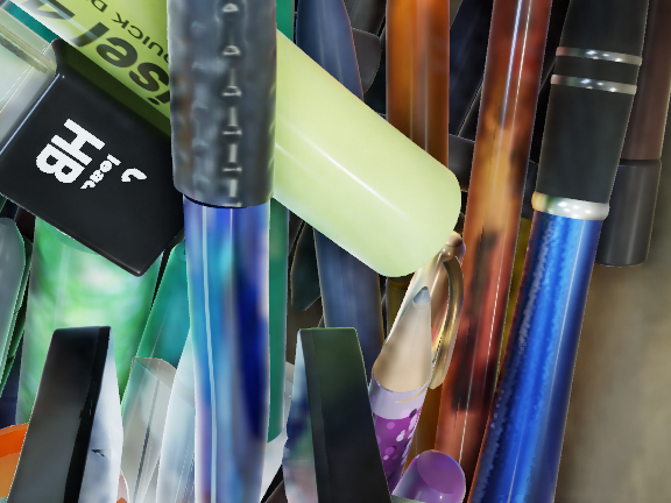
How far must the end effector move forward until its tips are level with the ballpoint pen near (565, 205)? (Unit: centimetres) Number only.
2
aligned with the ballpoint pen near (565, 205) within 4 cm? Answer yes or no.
No.
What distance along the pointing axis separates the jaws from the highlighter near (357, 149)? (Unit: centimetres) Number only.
1
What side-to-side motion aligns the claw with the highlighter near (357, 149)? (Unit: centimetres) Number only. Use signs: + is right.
2
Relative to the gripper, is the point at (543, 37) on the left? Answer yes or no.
No.
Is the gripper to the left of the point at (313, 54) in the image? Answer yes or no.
Yes.
